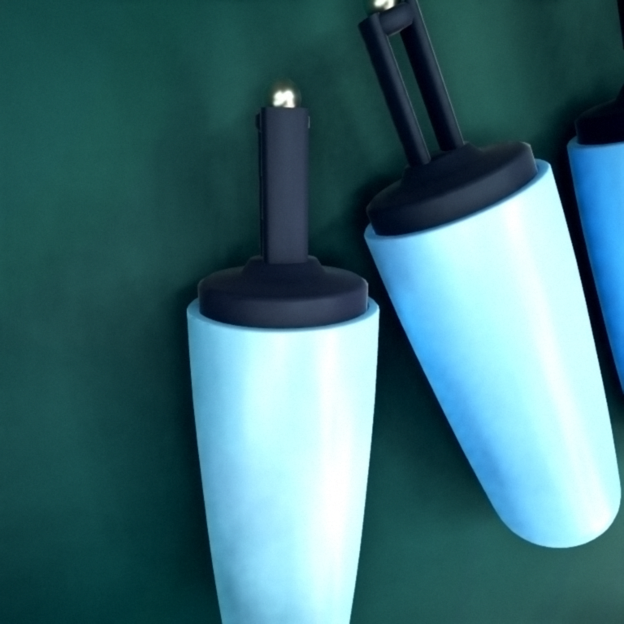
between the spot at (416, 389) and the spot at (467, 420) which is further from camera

the spot at (416, 389)

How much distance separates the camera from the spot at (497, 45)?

about 13.2 cm

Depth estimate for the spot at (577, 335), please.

about 11.2 cm

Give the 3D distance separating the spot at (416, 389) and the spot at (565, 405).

about 4.2 cm

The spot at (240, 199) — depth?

about 13.0 cm

